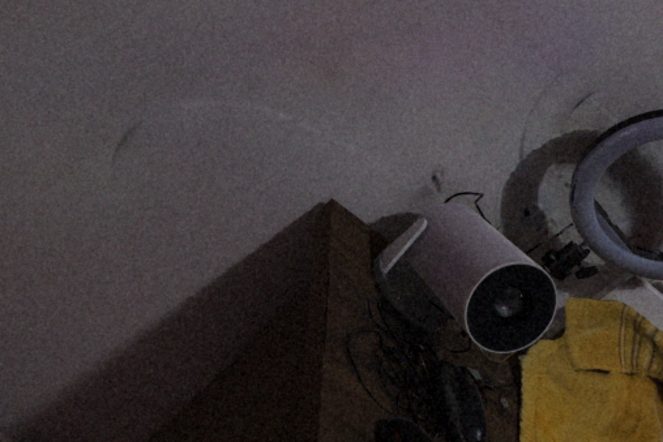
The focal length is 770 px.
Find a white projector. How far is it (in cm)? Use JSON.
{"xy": [486, 279], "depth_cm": 73.0}
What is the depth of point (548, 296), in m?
0.751
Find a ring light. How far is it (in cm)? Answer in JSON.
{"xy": [612, 141], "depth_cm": 81.3}
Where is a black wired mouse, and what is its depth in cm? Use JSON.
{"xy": [453, 395], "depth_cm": 75.6}
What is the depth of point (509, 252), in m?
0.755
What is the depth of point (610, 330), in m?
0.936
